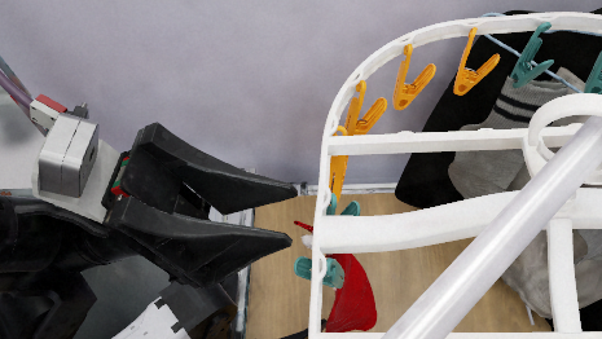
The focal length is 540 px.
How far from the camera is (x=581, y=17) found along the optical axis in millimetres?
449

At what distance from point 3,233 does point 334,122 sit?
254 millimetres

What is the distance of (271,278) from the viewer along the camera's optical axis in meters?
0.843

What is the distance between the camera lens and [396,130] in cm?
84.8

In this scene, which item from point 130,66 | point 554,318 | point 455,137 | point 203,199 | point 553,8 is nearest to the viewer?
point 554,318

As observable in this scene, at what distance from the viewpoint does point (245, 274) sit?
85.1 centimetres

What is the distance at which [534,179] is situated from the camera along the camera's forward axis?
0.265 metres

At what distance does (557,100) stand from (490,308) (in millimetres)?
581

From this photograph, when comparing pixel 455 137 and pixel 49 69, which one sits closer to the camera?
pixel 455 137

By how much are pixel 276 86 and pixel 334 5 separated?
0.166 meters

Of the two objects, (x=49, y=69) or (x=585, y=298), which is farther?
(x=49, y=69)

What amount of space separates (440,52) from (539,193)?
48.0 centimetres

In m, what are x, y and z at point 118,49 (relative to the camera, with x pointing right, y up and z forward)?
(-0.236, 0.156, 0.732)

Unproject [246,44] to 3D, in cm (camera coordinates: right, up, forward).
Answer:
(-6.9, 16.1, 71.1)

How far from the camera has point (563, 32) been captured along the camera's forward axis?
0.521 metres

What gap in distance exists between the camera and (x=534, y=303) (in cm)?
73.2

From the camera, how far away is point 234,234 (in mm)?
403
